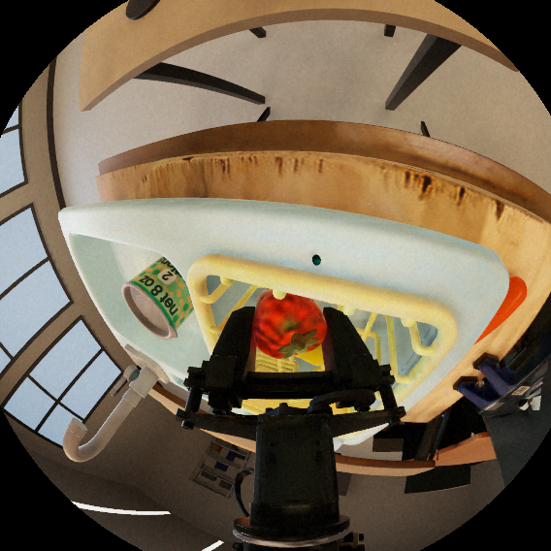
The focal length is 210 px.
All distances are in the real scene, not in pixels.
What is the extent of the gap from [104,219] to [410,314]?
0.611 ft

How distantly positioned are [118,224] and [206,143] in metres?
0.10

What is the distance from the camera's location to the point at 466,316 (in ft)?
0.21

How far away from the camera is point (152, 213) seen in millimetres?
94

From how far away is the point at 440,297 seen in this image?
2.60 inches

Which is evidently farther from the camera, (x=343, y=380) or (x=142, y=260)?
(x=142, y=260)

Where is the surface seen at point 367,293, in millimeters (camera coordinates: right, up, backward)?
(32, -6, -70)

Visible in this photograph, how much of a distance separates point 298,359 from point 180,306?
125 millimetres

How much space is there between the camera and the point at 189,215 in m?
0.09

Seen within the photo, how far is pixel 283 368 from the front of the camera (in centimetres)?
18.9

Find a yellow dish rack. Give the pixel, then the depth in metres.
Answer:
(390,303), 0.068 metres

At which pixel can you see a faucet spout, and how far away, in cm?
(132, 399), 20.8 cm

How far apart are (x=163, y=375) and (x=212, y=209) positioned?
0.881 ft

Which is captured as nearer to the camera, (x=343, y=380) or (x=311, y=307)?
(x=343, y=380)

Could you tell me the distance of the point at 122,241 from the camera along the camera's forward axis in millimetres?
118

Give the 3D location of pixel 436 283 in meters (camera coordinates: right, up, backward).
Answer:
(0.060, -0.003, -0.064)

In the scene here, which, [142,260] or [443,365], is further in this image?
[142,260]

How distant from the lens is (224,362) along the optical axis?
0.282 ft

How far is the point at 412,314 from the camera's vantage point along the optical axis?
0.218 feet
